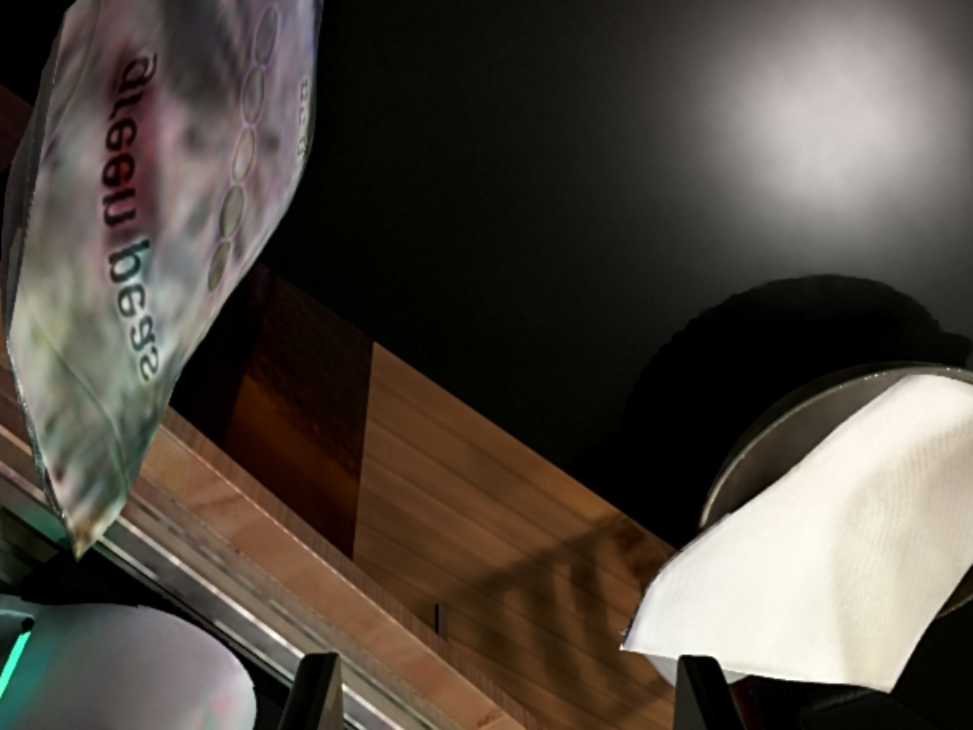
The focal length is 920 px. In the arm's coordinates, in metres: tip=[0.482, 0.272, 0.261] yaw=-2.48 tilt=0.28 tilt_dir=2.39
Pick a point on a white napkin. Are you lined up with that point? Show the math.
White napkin: at (784, 596)
Spot straight below the gripper: (464, 171)
Offset right in the picture ≈ 0.155 m
Offset up in the picture ≈ -0.196 m
Picture right, in the arm's axes = (cos(yaw), sin(yaw)) = (cos(-2.48), sin(-2.48)) = (-0.789, -0.614)
Picture up, in the arm's axes = (-sin(yaw), cos(yaw)) = (0.614, -0.789)
Move = offset right × picture right + offset up × picture up = 0.155 × (-0.789, -0.614) + (-0.196) × (0.614, -0.789) = (-0.243, 0.059) m
Goal = tip + move = (0.482, 0.272) + (-0.243, 0.059) = (0.239, 0.331) m
Length of the move = √((-0.243)² + 0.059²) = 0.250 m
Lined up (within 0.02 m)? 0.250 ≥ 0.02, so no
